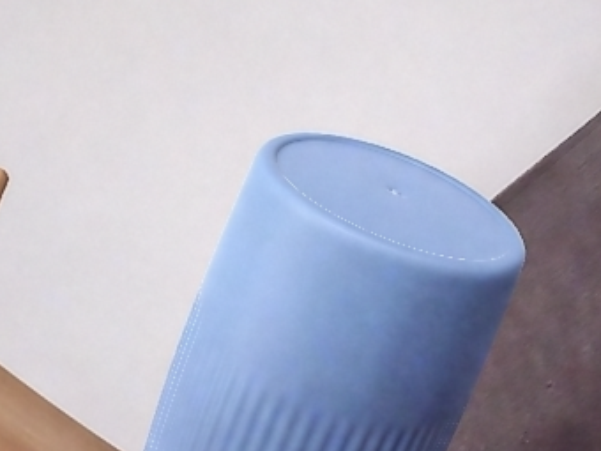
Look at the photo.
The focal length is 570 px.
- Camera-to-point at <161, 172> range?
- Approximately 62 centimeters
- What distance is the point at <571, 128> from the camera at?
- Approximately 57 centimeters
- Which one's further back, the point at <347, 122> or the point at <262, 407>?
- The point at <347, 122>
- what is distance of the point at <60, 68> to the camera
- Approximately 58 centimeters
